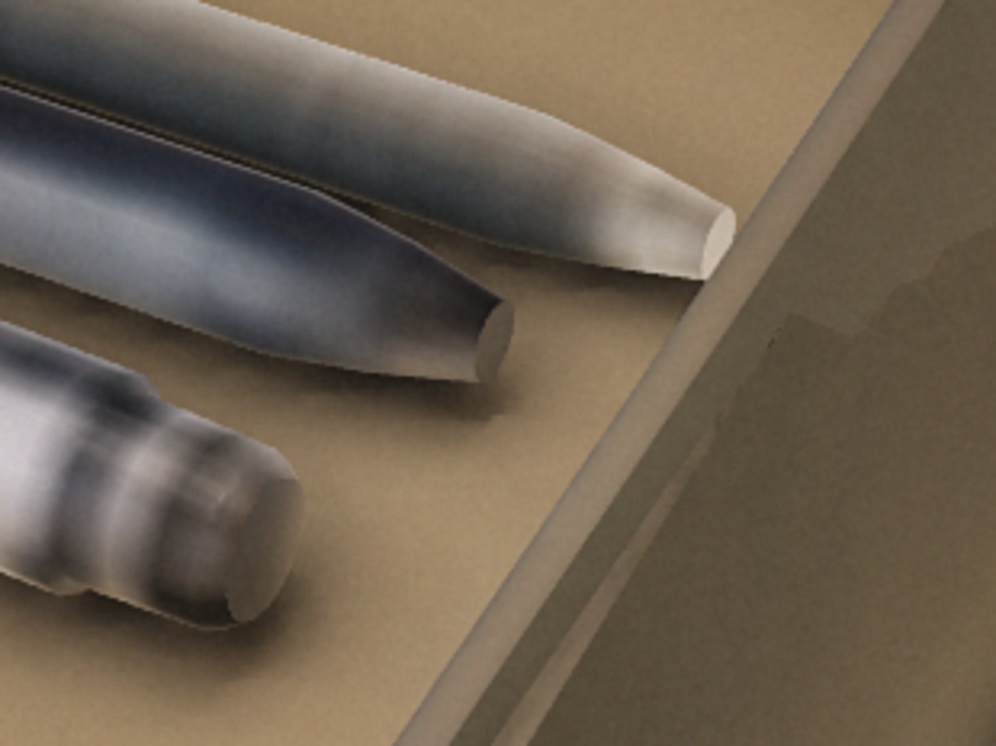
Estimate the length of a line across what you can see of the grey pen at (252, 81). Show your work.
Actual size ~ 1.1 cm
Opposite edges: (229, 154), (271, 25)
Size in pixels = sqrt((271 - 229)**2 + (154 - 25)**2) = 136 px
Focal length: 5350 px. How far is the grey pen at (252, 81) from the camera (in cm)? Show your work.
Depth = focal length * actual size / size in pixels = 5350 * 1.1 / 136 = 43.3 cm
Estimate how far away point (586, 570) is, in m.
0.321
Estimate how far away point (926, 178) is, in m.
0.348
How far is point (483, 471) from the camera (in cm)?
41.1
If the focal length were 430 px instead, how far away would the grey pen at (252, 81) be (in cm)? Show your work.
Depth = focal length * actual size / size in pixels = 430 * 1.1 / 136 = 3.5 cm
